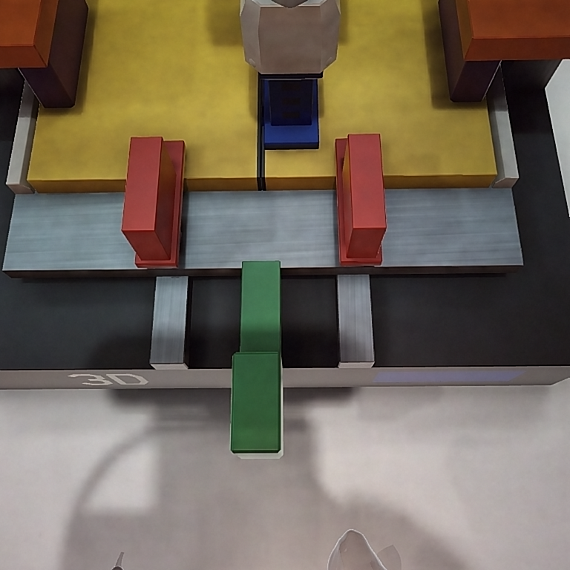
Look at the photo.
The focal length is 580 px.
From where this photo was taken, how far away is the spot at pixel [518, 297] in inches? 6.9
Less than 3.5 in between the lens and the spot at pixel [217, 225]? Reply YES or NO. NO
Camera-to-spot at pixel [462, 485] range in inches? 7.5
